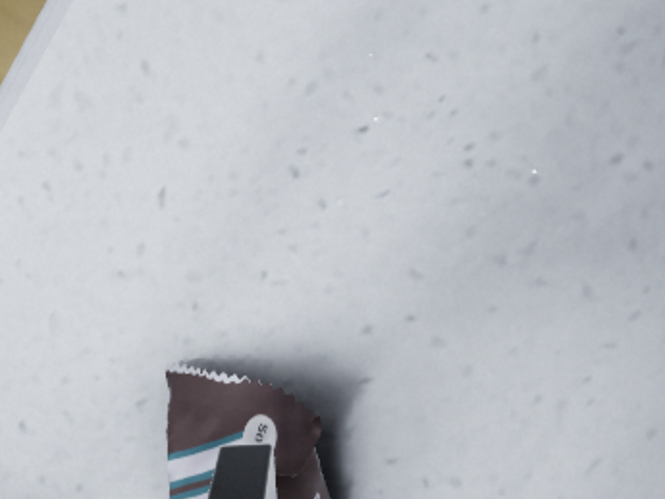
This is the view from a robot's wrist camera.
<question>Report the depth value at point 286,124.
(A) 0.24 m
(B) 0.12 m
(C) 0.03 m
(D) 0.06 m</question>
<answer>(A)</answer>
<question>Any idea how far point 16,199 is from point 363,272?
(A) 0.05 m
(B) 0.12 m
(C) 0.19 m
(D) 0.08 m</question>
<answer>(D)</answer>
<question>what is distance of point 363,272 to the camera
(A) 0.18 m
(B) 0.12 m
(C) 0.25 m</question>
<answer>(C)</answer>
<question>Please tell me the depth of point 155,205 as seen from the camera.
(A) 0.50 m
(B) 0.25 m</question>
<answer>(B)</answer>
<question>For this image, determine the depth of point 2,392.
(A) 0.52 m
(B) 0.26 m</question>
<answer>(B)</answer>
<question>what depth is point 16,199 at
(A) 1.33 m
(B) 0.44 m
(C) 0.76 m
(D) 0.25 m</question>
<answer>(D)</answer>
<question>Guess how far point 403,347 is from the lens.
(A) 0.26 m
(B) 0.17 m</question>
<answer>(A)</answer>
